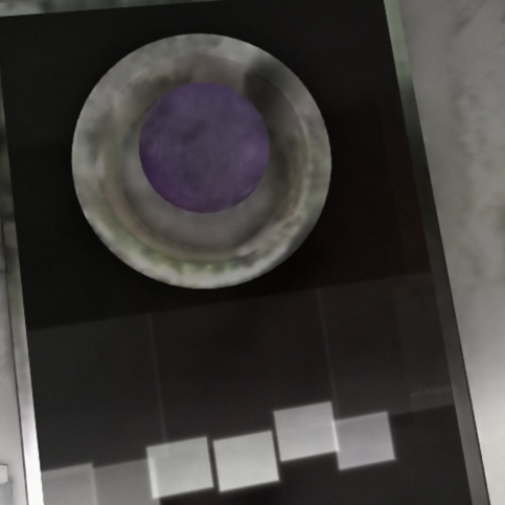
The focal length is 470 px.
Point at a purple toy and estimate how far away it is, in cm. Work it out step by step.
Pixel: (202, 141)
Edges: (204, 82), (204, 213)
Size in pixels = 213 - 82 = 131 px
Real size ≈ 7.7 cm
Distance = focal length × real size / size in pixels = 470 × 7.7 / 131 = 27.6 cm
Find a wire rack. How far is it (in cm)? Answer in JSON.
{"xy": [1, 240], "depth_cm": 30.5}
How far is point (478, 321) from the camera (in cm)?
34.1
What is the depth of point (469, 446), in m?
0.327
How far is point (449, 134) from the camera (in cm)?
35.3
